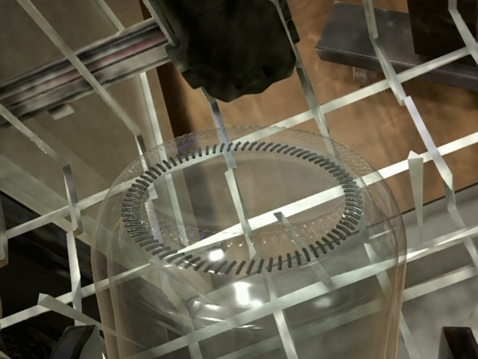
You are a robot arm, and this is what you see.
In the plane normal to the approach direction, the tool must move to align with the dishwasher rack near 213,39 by 2.8cm left and 5.0cm up.
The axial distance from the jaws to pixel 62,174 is 32.9cm.
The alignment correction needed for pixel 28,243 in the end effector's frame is 17.2cm left and 10.8cm down.
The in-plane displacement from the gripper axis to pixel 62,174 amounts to 16.6cm left and 8.2cm down.
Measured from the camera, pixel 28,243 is 47.0cm away.
